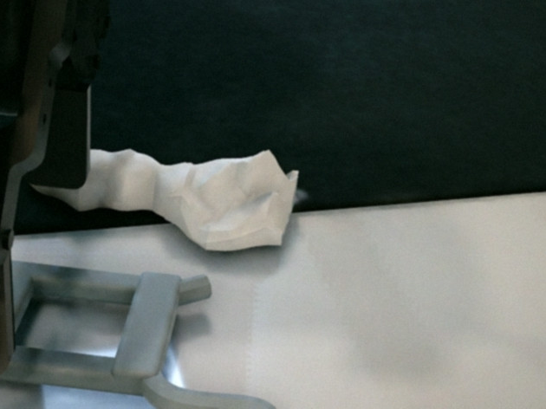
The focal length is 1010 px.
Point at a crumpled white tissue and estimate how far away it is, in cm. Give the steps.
Location: (214, 219)
Endpoints: (59, 199), (294, 200)
Span in the image = √((294 − 59)² + (200 − 199)²) = 235 px
Real span ≈ 8.9 cm
Depth = focal length × real span / span in the image = 1010 × 8.9 / 235 = 38.3 cm
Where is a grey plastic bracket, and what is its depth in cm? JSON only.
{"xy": [167, 291], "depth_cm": 32.7}
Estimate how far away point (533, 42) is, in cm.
56.7
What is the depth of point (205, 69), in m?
0.496
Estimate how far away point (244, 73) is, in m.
0.497
